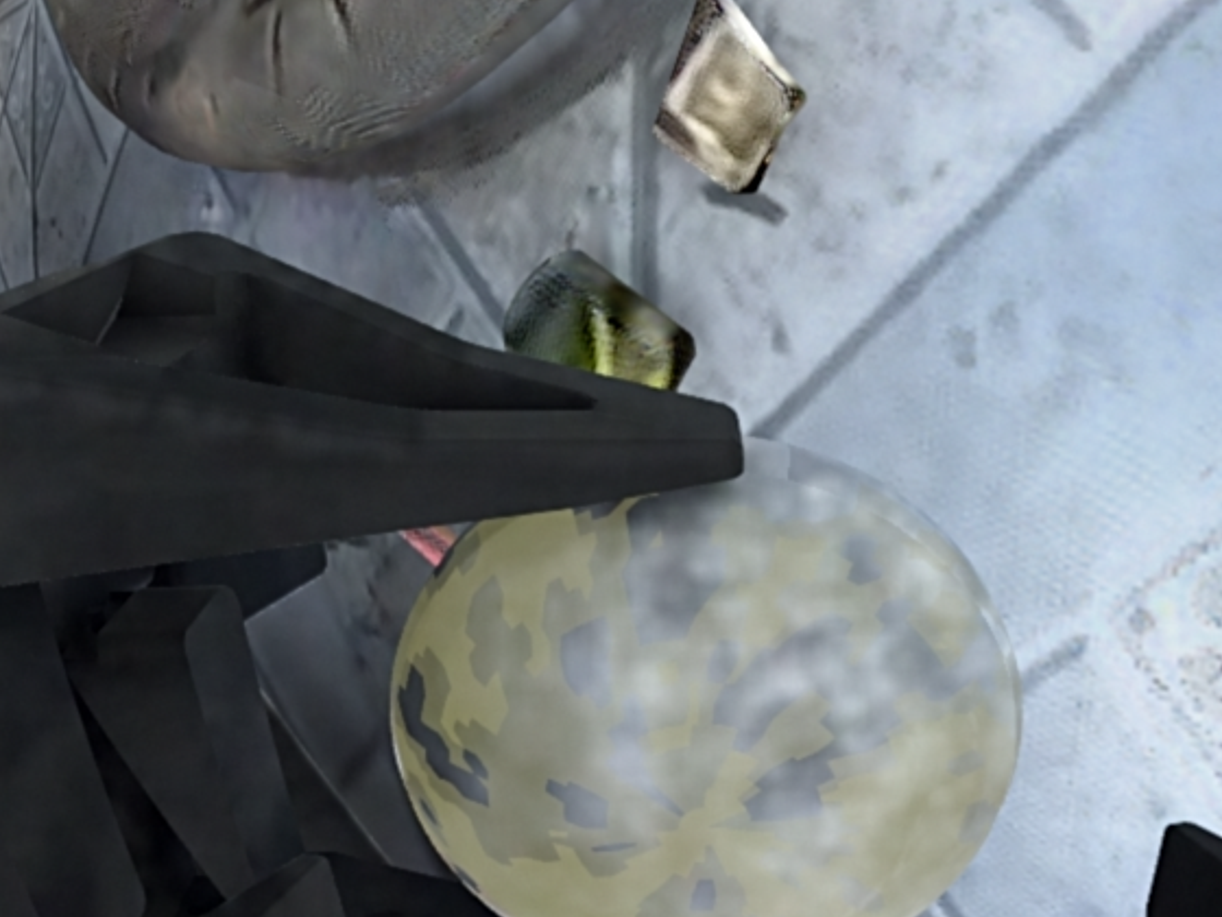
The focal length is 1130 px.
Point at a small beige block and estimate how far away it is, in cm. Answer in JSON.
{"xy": [727, 70], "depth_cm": 25.8}
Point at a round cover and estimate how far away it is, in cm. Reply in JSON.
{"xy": [839, 752], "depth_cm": 11.7}
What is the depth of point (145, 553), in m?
0.085
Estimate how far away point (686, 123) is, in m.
0.270
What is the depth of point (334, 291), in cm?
12.5
